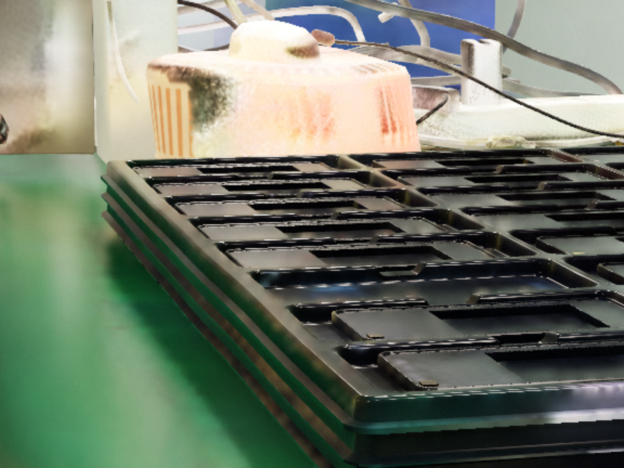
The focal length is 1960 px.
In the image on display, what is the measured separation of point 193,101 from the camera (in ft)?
3.90

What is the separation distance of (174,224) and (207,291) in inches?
3.44

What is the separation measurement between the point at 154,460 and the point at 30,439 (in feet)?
0.17

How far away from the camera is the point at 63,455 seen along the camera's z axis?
0.65 m

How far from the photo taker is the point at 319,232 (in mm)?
896

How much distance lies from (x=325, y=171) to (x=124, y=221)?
116 mm

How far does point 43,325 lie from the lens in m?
0.85

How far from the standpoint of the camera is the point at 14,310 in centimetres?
88.2

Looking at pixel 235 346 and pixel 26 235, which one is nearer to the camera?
pixel 235 346

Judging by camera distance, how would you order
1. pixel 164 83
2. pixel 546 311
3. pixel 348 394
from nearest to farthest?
pixel 348 394
pixel 546 311
pixel 164 83

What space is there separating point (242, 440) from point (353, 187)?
35.6 cm

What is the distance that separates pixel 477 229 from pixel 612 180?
6.39 inches

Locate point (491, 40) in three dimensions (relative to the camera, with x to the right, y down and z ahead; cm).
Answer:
(13.1, -14.1, 143.2)

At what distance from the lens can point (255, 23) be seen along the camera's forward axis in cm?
124.4

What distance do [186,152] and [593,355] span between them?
0.58 m

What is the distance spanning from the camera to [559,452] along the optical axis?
0.58m

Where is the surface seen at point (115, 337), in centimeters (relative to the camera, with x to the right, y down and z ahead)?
(-8.3, 4.4, 82.7)

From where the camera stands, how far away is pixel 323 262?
0.80 m

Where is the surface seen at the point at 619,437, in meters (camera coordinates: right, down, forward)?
(0.092, 0.061, 0.589)

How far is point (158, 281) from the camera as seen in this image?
899mm

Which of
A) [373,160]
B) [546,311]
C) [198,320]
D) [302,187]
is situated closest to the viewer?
[546,311]

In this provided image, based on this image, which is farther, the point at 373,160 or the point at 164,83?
the point at 164,83

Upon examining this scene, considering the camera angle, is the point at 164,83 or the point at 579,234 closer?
the point at 579,234
